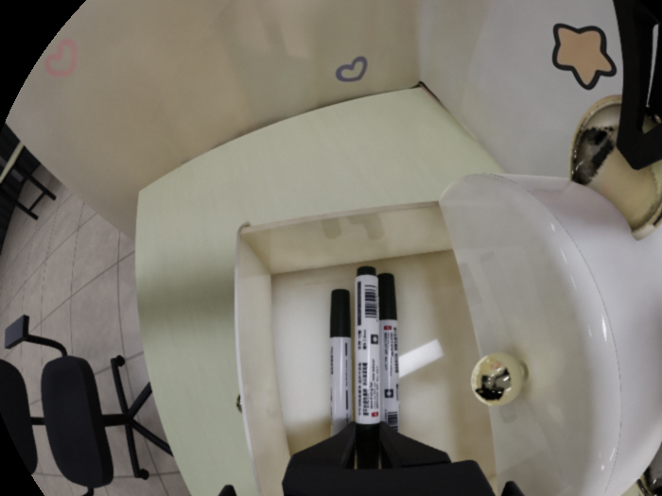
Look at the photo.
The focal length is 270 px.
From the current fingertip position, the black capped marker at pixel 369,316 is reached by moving 0.1 centimeters right, 7.2 centimeters up and 1.7 centimeters forward.
